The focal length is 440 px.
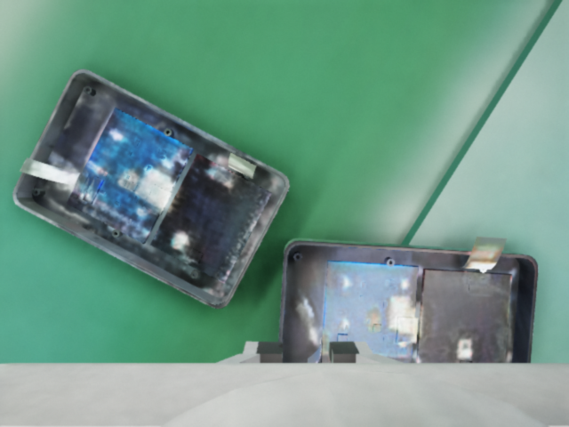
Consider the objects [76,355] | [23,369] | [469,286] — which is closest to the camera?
[23,369]

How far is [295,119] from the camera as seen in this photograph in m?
0.236

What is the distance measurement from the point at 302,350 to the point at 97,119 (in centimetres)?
16.1

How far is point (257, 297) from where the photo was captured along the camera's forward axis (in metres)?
0.240

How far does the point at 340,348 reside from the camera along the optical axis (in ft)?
0.541

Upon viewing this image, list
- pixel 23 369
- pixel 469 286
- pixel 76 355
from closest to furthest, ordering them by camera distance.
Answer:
pixel 23 369 < pixel 469 286 < pixel 76 355

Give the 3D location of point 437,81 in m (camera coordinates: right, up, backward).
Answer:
(0.082, 0.071, -0.235)

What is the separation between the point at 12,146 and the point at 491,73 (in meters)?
0.259

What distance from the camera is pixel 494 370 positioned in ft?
0.388

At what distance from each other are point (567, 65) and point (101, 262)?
0.865ft

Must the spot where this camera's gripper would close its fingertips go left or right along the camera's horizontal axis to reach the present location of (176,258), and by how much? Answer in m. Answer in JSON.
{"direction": "left", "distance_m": 0.065}

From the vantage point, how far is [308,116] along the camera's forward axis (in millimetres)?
236

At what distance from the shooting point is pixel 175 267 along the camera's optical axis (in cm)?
23.4

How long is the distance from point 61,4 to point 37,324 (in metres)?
0.172

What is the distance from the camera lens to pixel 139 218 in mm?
231

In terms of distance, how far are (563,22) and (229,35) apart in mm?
170

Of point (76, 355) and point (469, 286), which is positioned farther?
point (76, 355)

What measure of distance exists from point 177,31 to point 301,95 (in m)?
0.074

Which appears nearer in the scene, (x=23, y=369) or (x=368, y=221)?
(x=23, y=369)

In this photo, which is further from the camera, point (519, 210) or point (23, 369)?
point (519, 210)

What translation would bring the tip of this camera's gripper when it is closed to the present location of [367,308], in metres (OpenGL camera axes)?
(0.033, 0.011, -0.043)

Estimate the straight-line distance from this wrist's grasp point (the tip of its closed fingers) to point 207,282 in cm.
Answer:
7.8

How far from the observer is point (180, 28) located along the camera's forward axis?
23.4cm

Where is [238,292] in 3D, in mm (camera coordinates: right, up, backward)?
(-25, -43, -239)

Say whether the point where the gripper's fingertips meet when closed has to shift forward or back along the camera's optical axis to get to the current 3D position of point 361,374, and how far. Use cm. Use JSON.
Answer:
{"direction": "back", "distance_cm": 12.6}

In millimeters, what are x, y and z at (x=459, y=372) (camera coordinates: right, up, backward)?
(47, -42, -117)

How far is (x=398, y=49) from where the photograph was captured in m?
0.235
